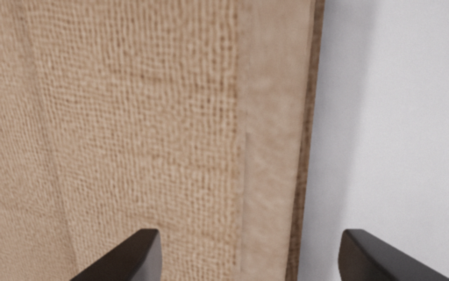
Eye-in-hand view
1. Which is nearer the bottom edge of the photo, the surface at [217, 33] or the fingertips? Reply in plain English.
The fingertips are closer to the bottom edge than the surface at [217, 33].
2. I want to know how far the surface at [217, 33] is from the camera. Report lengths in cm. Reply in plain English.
Estimated at 11.3 cm.
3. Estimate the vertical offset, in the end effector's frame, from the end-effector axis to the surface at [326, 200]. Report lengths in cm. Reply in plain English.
The gripper's vertical error to the surface at [326, 200], expressed in its own frame, is 2.8 cm down.
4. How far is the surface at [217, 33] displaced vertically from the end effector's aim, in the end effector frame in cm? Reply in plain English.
Roughly 3.4 cm up.
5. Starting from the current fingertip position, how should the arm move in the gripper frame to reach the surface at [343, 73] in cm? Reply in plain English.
Go 3.1 cm right, 2.0 cm up and 5.4 cm forward.
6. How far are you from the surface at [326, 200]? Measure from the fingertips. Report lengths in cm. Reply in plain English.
Around 6.7 cm to the surface at [326, 200].
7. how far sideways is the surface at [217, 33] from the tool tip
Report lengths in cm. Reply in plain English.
0.8 cm left.
